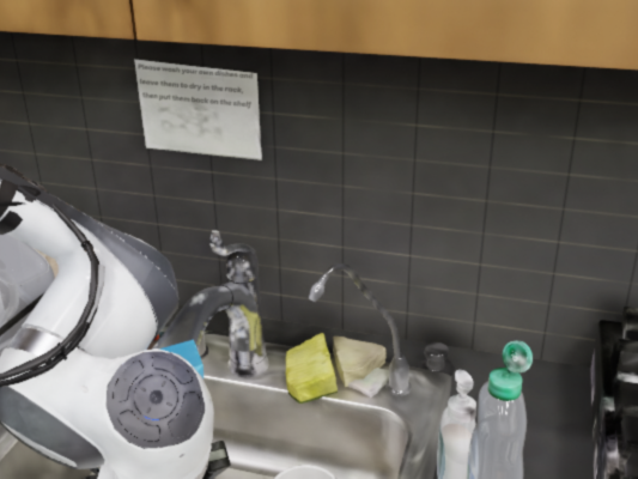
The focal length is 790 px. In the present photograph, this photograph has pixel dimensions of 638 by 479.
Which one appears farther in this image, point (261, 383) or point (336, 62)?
point (261, 383)

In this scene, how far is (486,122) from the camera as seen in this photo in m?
0.986

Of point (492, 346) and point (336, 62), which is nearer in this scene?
point (336, 62)

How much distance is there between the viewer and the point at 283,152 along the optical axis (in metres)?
1.082

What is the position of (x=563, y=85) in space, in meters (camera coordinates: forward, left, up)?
(0.939, -0.289, 0.182)

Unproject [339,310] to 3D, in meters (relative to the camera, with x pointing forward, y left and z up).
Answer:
(1.181, -0.030, -0.106)

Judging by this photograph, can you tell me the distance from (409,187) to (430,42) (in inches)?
16.07

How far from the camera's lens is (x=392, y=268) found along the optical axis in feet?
3.680

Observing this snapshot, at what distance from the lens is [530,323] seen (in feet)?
3.617

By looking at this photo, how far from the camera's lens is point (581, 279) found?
105.0 cm

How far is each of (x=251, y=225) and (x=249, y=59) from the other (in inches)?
9.71

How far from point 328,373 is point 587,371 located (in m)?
0.362

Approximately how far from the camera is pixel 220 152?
43.59 inches

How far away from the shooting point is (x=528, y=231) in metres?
1.039

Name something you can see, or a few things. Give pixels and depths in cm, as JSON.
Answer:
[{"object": "faucet spout", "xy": [207, 303], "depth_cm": 89.4}, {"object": "pale sponge", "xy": [370, 358], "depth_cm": 107.4}, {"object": "dish soap bottle", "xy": [508, 422], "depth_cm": 73.3}, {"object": "shiny grey fixture", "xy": [243, 261], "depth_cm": 101.9}, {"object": "yellow sponge", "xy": [309, 374], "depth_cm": 105.2}]

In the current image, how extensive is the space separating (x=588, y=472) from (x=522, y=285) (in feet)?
0.849

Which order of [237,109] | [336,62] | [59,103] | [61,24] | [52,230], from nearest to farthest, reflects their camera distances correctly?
[52,230], [61,24], [336,62], [237,109], [59,103]

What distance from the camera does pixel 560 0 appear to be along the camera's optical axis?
61.7 centimetres
